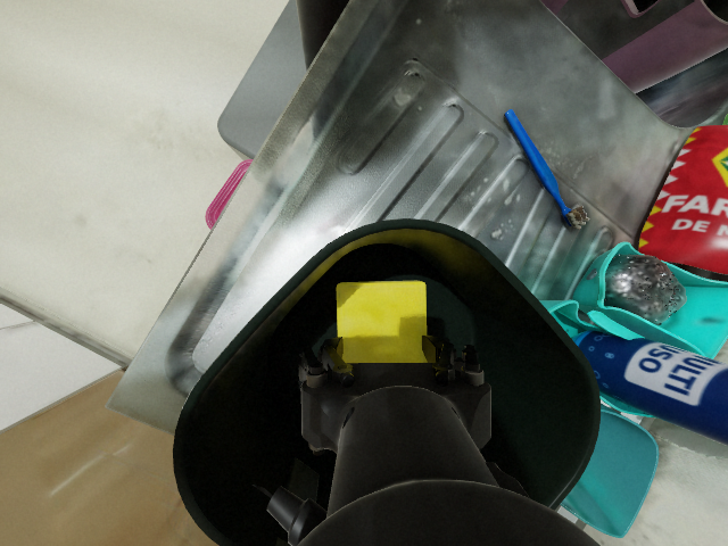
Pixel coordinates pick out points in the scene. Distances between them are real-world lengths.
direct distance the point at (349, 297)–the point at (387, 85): 8.5 inches
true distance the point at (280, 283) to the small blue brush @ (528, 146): 11.9 inches
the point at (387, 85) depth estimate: 8.8 inches
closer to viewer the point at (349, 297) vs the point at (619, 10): the point at (349, 297)
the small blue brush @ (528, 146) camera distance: 9.5 inches
